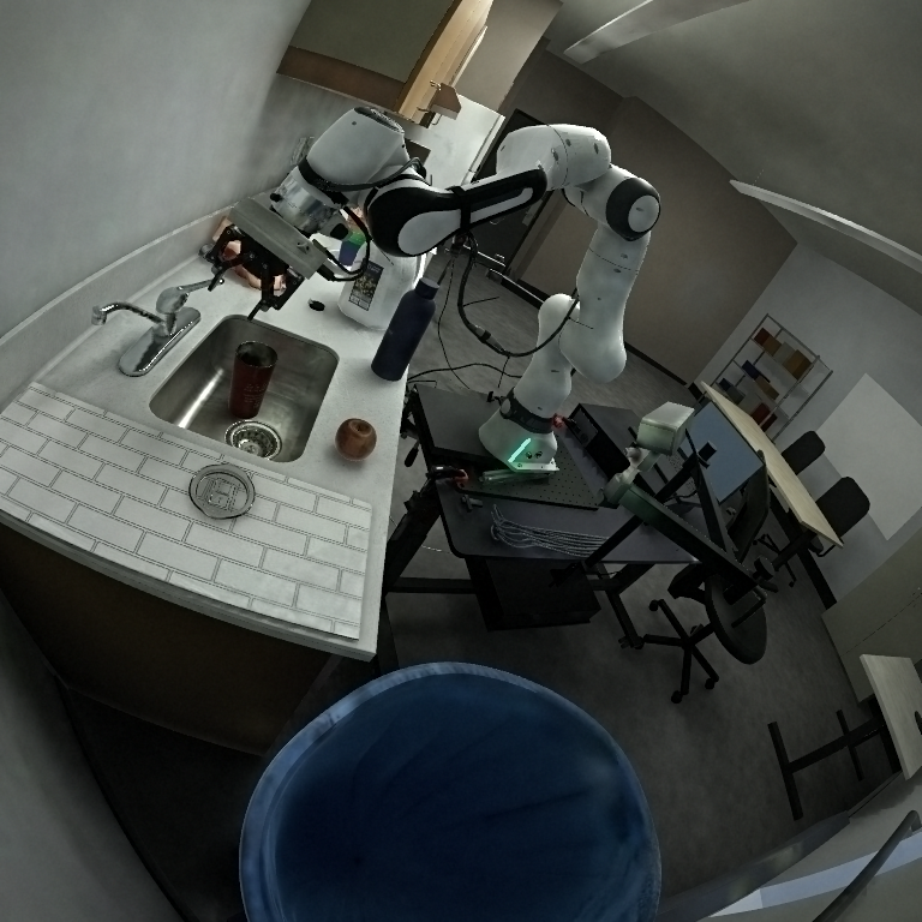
30 millimetres of clearance, enough for the apple? no
closest to cam between the tumbler at 241,396 and the apple? the apple
the dark blue water bottle at 413,307, width
Answer in mm. 69 millimetres
From where the camera stands, is the white brick-pattern mat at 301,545 or the cabinet door at 400,108 closer? the white brick-pattern mat
